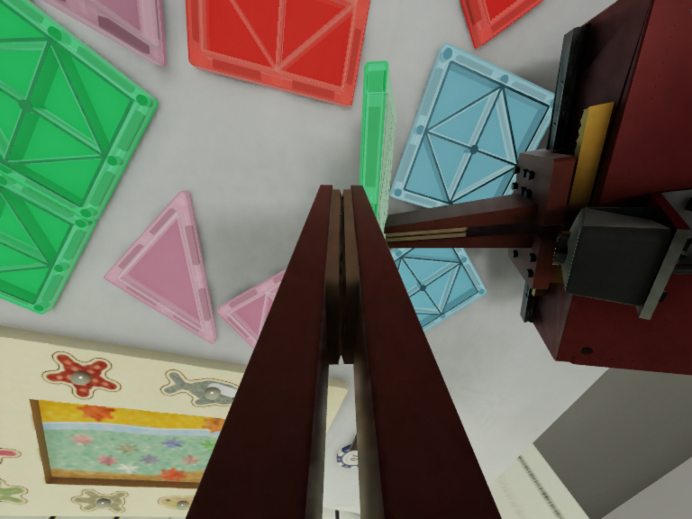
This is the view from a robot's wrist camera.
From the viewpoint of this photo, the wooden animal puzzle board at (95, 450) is 19.6 cm away.
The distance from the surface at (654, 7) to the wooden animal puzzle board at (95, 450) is 40.0 cm.
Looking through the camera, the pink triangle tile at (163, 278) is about 13.9 cm away.
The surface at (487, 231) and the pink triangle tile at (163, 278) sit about 18.4 cm from each other.
